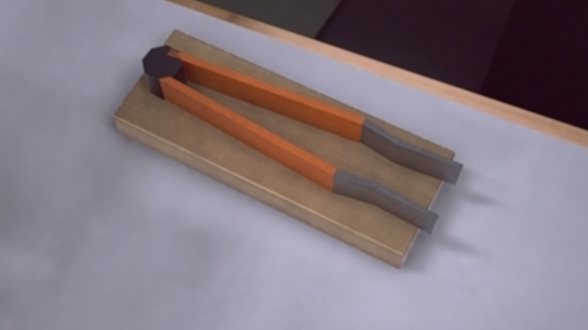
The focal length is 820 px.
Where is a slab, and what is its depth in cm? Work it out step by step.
Pixel: (154, 134)
Edges: (125, 99), (405, 258)
Size in pixels = sqrt((405 - 125)^2 + (258 - 99)^2) = 322 px
Actual size ≈ 19.9 cm
Distance = focal length * actual size / size in pixels = 820 * 19.9 / 322 = 50.7 cm
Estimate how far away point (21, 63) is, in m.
0.56
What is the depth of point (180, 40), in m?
0.54
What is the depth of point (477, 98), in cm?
56.3
